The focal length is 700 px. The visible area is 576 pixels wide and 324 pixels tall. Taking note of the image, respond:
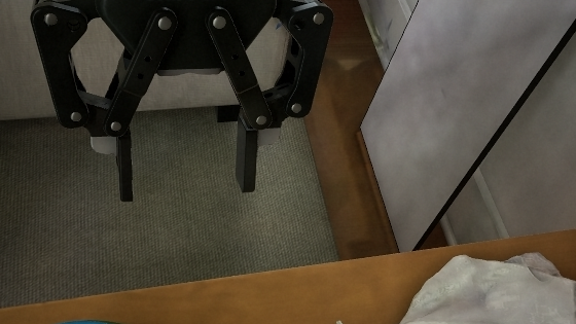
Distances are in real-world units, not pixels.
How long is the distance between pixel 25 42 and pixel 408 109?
67.1cm

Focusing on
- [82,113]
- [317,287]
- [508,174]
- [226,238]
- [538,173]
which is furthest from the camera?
[226,238]

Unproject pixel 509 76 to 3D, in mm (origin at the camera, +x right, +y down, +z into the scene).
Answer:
(313, -121, 991)

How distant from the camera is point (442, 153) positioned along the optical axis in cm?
117.5

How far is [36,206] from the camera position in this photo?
1282 millimetres

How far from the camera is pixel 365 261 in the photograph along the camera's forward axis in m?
0.446

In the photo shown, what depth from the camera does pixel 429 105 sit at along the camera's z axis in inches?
47.92

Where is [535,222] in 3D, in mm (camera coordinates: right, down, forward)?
(397, 97, 1122)

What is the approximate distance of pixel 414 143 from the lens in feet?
4.183

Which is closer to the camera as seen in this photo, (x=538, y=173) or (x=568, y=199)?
(x=568, y=199)

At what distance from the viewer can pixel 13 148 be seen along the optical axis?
135.1cm

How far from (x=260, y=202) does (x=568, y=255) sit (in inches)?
36.21

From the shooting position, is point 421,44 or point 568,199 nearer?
point 568,199

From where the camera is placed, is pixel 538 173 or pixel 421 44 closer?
pixel 538 173

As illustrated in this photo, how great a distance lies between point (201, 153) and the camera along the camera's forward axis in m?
1.407

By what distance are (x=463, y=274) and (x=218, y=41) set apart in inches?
8.47

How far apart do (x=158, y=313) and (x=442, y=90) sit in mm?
861

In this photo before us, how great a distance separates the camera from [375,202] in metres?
1.406

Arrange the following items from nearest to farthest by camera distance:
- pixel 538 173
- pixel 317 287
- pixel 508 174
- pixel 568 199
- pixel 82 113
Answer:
1. pixel 82 113
2. pixel 317 287
3. pixel 568 199
4. pixel 538 173
5. pixel 508 174

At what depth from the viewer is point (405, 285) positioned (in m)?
0.439

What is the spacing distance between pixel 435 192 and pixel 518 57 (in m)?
0.311

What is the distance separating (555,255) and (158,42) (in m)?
0.303

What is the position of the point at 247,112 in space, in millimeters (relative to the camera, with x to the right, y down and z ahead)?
(-20, -25, 354)
